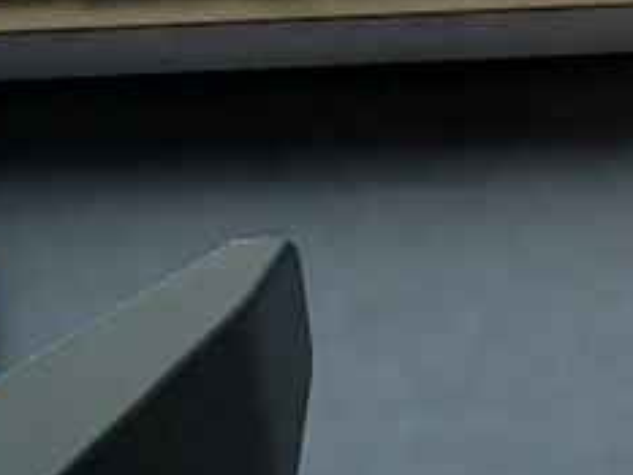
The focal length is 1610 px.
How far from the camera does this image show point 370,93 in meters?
0.316

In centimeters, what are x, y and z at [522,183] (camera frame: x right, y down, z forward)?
(3.9, -1.0, 30.7)

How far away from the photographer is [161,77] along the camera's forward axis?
1.061 ft

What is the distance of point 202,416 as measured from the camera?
0.090 m

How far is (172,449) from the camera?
8.6 cm

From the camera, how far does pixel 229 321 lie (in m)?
0.094

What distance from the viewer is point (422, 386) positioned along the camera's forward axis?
0.303 metres

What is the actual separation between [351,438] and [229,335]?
21.3 cm

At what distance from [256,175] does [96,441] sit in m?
0.239

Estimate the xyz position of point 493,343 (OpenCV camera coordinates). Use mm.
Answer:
(33, 20, 302)

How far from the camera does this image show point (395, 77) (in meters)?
0.315

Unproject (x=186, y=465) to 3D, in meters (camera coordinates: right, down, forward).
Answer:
(-0.007, 0.012, 0.088)

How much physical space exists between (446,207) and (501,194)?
0.011 m

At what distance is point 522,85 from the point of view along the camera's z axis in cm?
31.1

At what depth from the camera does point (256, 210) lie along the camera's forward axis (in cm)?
31.5
